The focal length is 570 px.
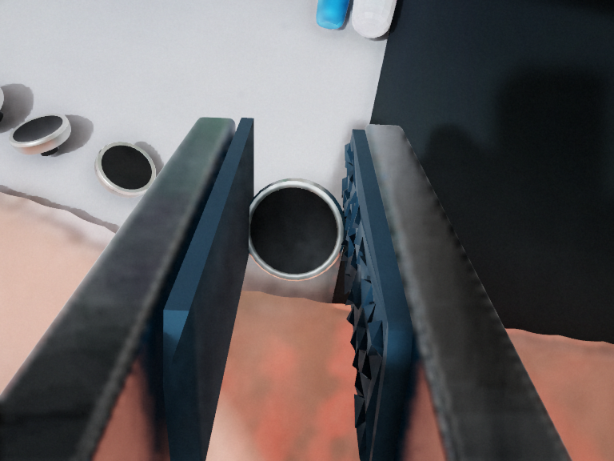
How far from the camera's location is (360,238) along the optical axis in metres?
0.07

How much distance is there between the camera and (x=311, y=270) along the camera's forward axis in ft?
0.30

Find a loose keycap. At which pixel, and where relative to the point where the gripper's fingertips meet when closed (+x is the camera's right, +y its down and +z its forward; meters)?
(129, 162), offset (-0.048, -0.010, 0.063)

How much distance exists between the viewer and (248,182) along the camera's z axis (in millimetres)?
86

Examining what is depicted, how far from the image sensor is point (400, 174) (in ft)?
0.24

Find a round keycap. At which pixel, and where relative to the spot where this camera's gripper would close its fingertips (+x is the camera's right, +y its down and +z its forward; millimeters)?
(308, 233), offset (2, 9, -5)

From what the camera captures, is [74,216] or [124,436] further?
[74,216]

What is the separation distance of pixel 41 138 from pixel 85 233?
0.03 metres

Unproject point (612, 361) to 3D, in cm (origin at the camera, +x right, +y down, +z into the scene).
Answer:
(7.9, 3.4, 14.9)

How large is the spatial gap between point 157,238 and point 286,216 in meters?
0.04

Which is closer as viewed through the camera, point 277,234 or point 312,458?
point 277,234

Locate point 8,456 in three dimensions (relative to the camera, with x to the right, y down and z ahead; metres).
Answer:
(-0.017, 0.013, 0.032)

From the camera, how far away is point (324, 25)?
0.592 feet

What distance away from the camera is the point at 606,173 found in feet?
0.55

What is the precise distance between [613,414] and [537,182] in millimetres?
65

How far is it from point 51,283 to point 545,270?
132 mm

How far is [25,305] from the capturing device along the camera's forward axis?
14.6cm

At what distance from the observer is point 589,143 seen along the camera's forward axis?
0.561ft

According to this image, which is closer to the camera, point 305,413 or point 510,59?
point 305,413
